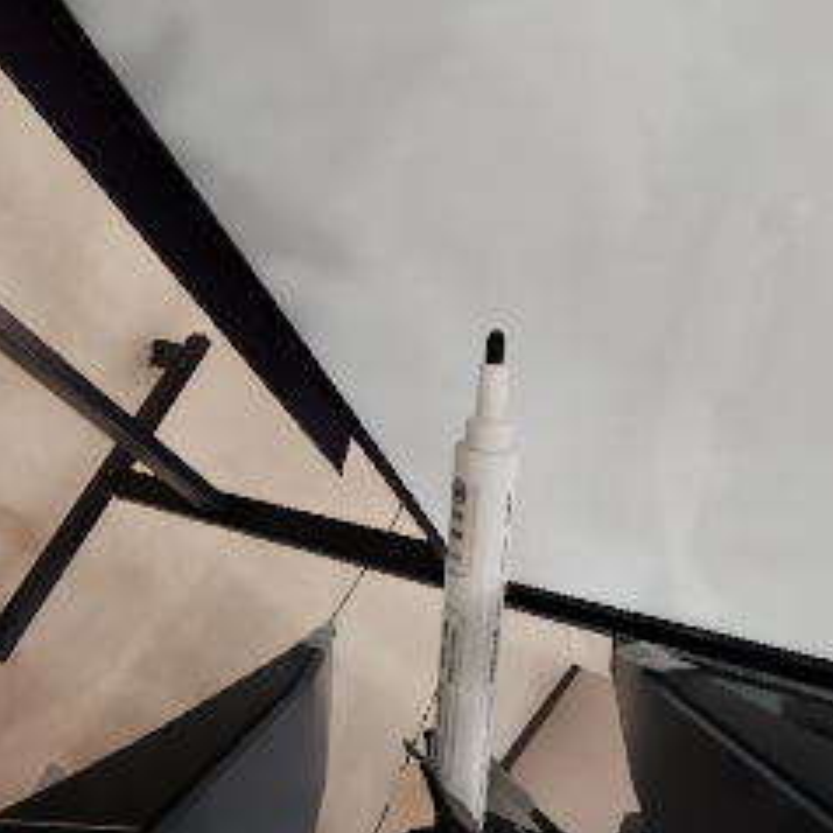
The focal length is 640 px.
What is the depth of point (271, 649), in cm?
136.2
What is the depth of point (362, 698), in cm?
168.9
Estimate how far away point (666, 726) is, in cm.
8.4
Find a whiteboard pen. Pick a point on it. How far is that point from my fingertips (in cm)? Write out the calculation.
Where the fingertips would meet: at (471, 670), depth ≈ 11.1 cm
Whiteboard pen: at (460, 719), depth ≈ 15.7 cm
Ahead = object depth - fingertip depth = 15.7 - 11.1 = 4.6 cm
Right of the fingertips ≈ -0.1 cm
Down from the fingertips ≈ 2.9 cm
Total distance = √(ahead² + right² + down²) = √(4.6² + (-0.1)² + 2.9²) = 5.4 cm
